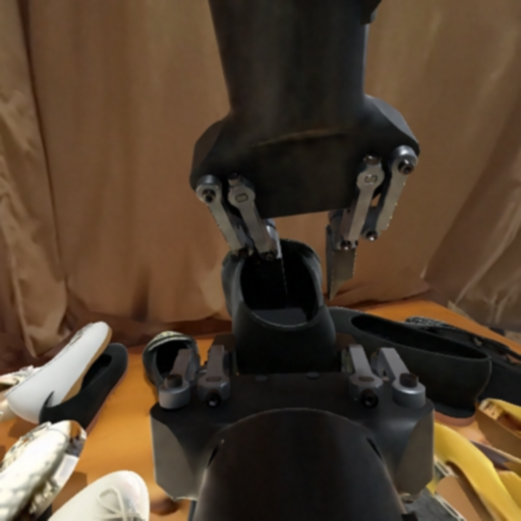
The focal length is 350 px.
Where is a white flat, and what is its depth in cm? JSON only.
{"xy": [71, 359], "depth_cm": 50.8}
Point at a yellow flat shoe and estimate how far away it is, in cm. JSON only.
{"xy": [507, 414], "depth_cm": 37.5}
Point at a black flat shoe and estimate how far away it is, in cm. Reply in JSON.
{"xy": [456, 417], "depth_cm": 42.0}
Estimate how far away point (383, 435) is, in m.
0.100
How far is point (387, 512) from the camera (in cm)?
6.3
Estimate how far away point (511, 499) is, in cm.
27.7
